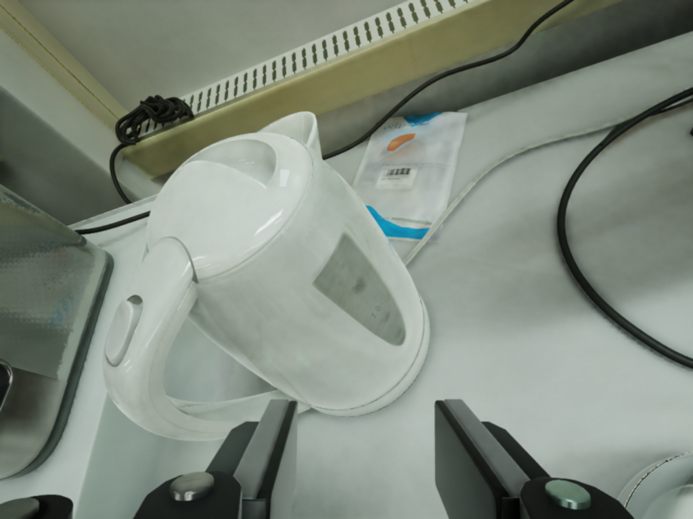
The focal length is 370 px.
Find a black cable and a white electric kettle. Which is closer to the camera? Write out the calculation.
Black cable: pixel (591, 295), depth ≈ 32.2 cm
White electric kettle: pixel (313, 322), depth ≈ 20.7 cm
Comparison: 20.7 < 32.2
Closer: white electric kettle
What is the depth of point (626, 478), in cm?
26.0
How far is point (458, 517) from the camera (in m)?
0.071
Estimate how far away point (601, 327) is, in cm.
31.3
